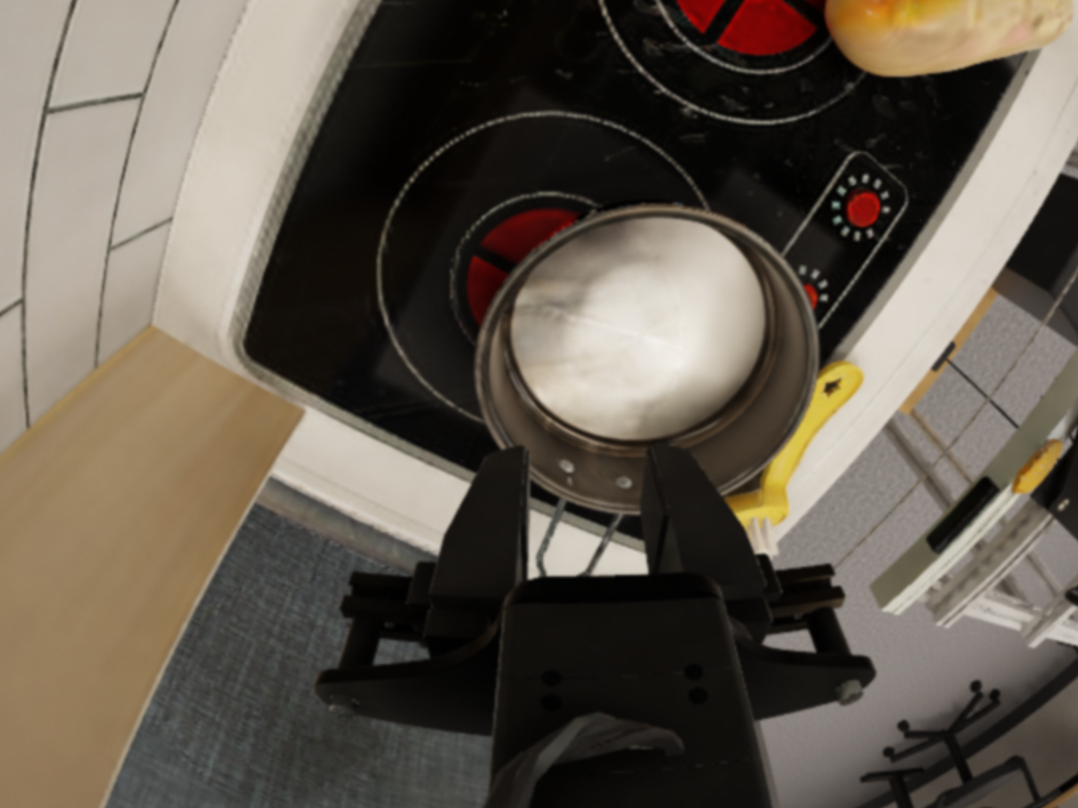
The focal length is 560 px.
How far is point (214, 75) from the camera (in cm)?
14.1
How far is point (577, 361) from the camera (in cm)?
18.0
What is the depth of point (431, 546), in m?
0.225
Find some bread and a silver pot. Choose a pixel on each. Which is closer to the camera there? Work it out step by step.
Bread: at (896, 10), depth ~ 10.9 cm
Silver pot: at (577, 339), depth ~ 17.7 cm
Comparison: 10.9 < 17.7
Closer to the camera: bread
